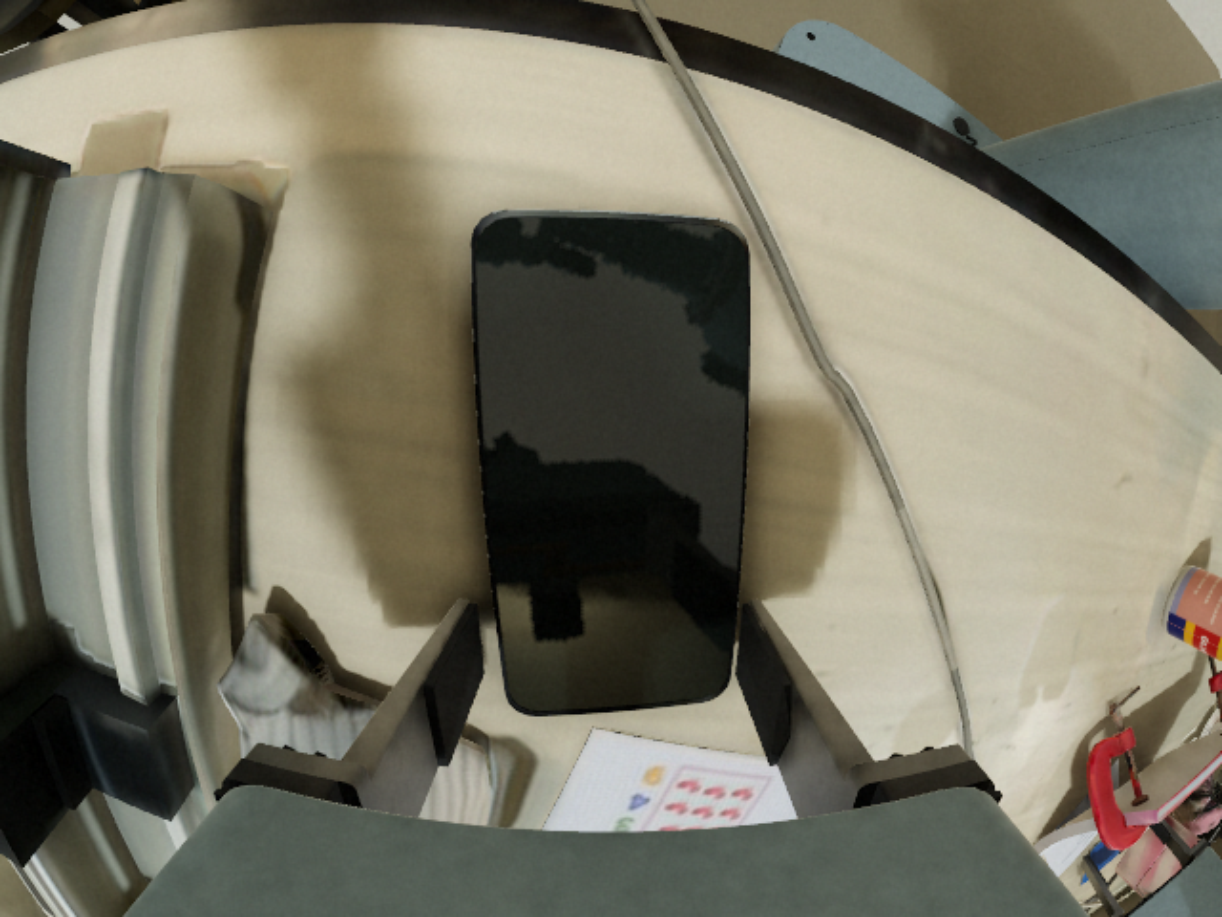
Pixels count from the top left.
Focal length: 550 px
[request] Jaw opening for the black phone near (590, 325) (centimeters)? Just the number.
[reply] 8.4
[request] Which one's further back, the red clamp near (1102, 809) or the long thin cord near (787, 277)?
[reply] red clamp
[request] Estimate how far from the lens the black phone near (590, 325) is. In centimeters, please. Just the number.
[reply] 16.1
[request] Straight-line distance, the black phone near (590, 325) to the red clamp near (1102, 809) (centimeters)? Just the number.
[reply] 46.1
